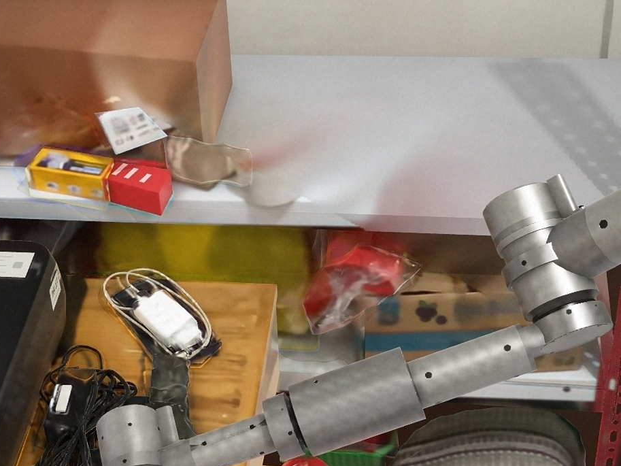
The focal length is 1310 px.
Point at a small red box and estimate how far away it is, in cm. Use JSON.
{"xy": [150, 182], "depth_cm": 161.7}
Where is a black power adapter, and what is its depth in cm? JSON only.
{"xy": [79, 400], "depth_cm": 143.5}
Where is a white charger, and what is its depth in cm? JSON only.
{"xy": [175, 327], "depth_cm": 153.3}
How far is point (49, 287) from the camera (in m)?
1.515
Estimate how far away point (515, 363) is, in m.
0.992
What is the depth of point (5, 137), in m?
1.714
